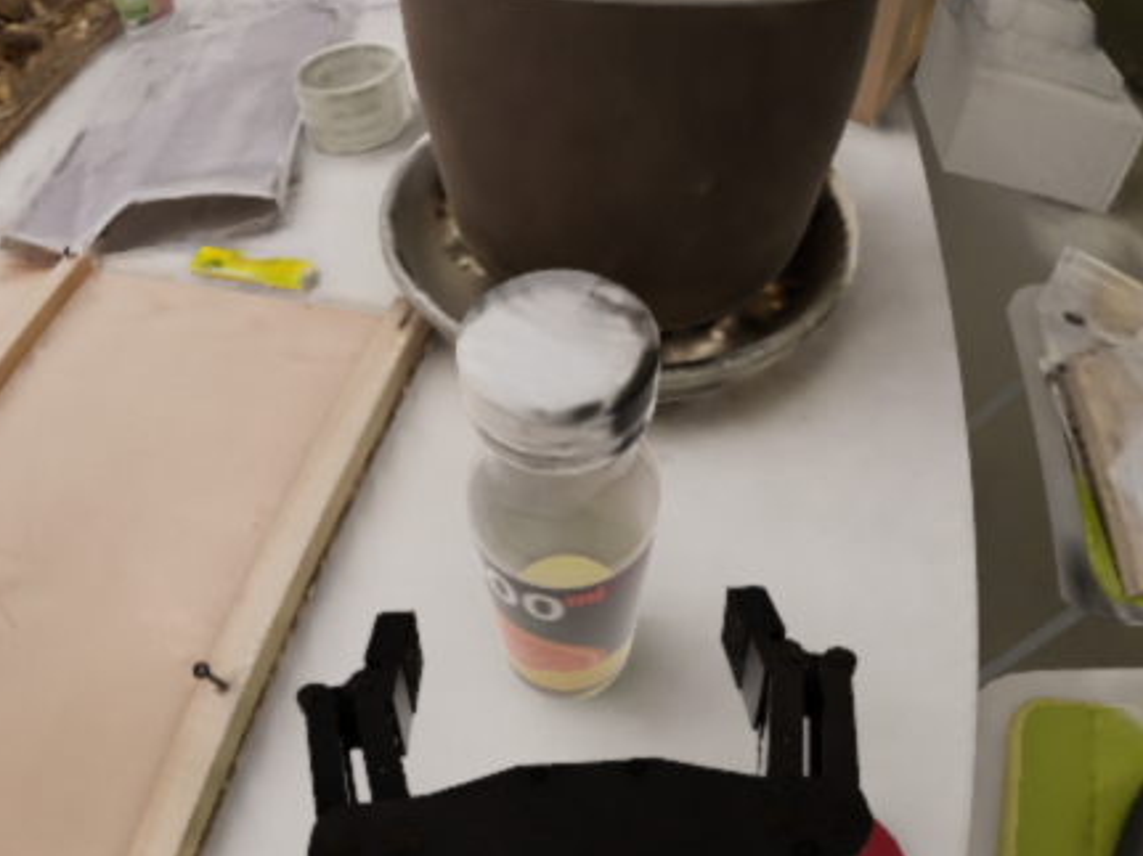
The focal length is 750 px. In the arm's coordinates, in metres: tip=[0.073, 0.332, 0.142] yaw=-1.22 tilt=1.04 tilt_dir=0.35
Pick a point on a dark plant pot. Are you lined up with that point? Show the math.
Dark plant pot: pixel (632, 59)
Spot straight below the gripper: (572, 734)
Gap right in the image ≈ 0.034 m
Gap up in the image ≈ 0.179 m
Image right, in the arm's axes = (cos(yaw), sin(yaw)) = (cos(-1.22), sin(-1.22)) = (0.344, -0.939)
Image up, in the arm's axes = (-sin(yaw), cos(yaw)) = (0.939, 0.344)
Move = gap right × image right + gap up × image up = 0.034 × (0.344, -0.939) + 0.179 × (0.939, 0.344) = (0.180, 0.030) m
New position = tip + move = (0.073, 0.332) + (0.180, 0.030) = (0.253, 0.362) m
Length of the move = √(0.180² + 0.030²) = 0.182 m
Lined up (within 0.02 m)? 0.182 ≥ 0.02, so no
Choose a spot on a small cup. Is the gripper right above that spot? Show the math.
Small cup: pixel (351, 96)
Spot straight below the gripper: (572, 734)
Gap right in the image ≈ -0.125 m
Gap up in the image ≈ 0.406 m
Image right, in the arm's axes = (cos(yaw), sin(yaw)) = (cos(-1.22), sin(-1.22)) = (0.344, -0.939)
Image up, in the arm's axes = (-sin(yaw), cos(yaw)) = (0.939, 0.344)
Move = gap right × image right + gap up × image up = -0.125 × (0.344, -0.939) + 0.406 × (0.939, 0.344) = (0.338, 0.257) m
New position = tip + move = (0.073, 0.332) + (0.338, 0.257) = (0.411, 0.589) m
Length of the move = √(0.338² + 0.257²) = 0.425 m
Lined up (within 0.02 m)? 0.425 ≥ 0.02, so no
